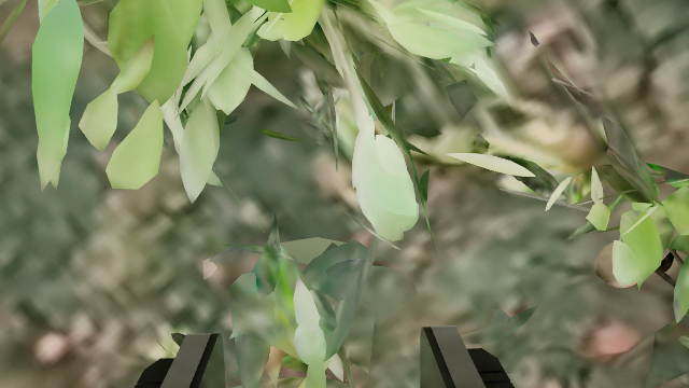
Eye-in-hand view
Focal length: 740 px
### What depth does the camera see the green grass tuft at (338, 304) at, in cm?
18.1 cm

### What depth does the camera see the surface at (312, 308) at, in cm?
15.9 cm

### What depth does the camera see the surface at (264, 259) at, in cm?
17.6 cm

